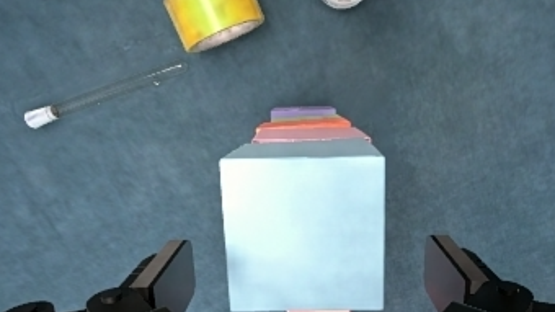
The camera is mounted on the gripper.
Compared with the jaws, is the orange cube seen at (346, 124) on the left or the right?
right
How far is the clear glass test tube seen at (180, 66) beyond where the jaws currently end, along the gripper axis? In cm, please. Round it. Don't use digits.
thirty-four centimetres
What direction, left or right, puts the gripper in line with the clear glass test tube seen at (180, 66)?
left
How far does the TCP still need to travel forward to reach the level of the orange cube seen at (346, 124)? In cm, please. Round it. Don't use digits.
sixteen centimetres
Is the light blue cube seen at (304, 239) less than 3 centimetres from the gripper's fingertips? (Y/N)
Y
